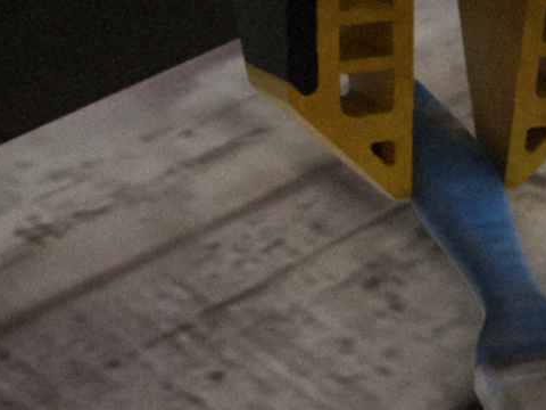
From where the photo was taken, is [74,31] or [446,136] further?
[74,31]

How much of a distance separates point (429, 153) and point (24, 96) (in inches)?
46.49

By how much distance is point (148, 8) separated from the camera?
174.8cm

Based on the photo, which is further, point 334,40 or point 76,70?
point 76,70

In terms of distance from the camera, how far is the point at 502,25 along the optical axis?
490mm

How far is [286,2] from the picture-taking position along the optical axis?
1.511 ft

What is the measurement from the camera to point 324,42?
467 millimetres

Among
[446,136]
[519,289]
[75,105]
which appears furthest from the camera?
[75,105]

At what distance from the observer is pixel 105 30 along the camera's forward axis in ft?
5.668

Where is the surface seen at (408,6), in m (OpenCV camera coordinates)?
(0.026, -0.038, 0.468)

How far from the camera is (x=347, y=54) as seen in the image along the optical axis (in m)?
0.479

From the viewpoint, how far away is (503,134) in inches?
19.46

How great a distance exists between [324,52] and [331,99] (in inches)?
0.42

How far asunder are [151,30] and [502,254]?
1265 millimetres

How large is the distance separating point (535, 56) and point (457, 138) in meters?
0.032

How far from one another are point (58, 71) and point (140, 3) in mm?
101

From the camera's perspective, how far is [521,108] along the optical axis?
1.597ft

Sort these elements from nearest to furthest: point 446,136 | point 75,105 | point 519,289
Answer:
point 519,289
point 446,136
point 75,105

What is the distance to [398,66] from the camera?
47.4 centimetres

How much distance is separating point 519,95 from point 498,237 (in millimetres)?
30

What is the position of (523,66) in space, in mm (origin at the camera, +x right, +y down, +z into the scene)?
(50, -27, 482)

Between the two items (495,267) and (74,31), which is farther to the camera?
(74,31)

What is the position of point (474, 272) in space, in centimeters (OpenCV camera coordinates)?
(3.9, 1.3, 46.9)
